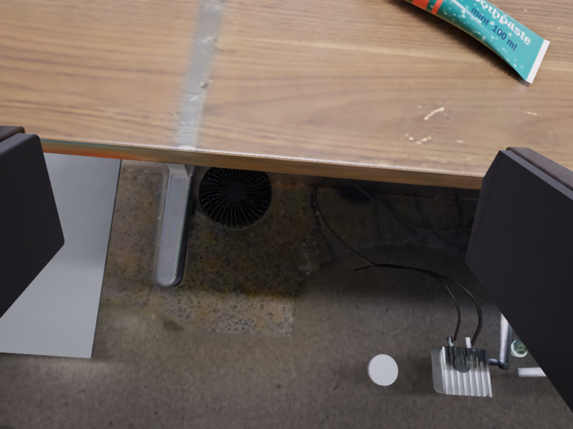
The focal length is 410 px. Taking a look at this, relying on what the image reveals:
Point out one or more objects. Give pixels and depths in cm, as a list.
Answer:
- black fan (234, 187): 113.6 cm

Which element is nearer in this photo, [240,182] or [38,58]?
[38,58]

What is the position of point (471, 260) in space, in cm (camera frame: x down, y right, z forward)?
(0.9, 3.7, 8.0)

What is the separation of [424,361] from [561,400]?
377mm

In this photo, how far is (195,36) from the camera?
1.107 feet

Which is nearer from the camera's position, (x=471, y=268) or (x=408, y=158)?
(x=471, y=268)

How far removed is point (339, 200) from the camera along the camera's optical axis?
1242mm

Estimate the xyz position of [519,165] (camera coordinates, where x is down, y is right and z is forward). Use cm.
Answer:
(-0.8, 3.8, 6.6)

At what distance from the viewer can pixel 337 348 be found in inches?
43.03

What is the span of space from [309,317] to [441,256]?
0.436 meters

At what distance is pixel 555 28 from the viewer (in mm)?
369

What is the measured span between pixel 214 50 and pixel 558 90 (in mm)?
292

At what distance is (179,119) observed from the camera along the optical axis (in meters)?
0.309

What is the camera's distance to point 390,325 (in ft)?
3.688

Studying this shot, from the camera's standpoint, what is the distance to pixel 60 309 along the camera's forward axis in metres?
0.796

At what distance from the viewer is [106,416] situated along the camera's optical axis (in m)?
1.000

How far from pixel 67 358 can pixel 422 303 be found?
3.152ft
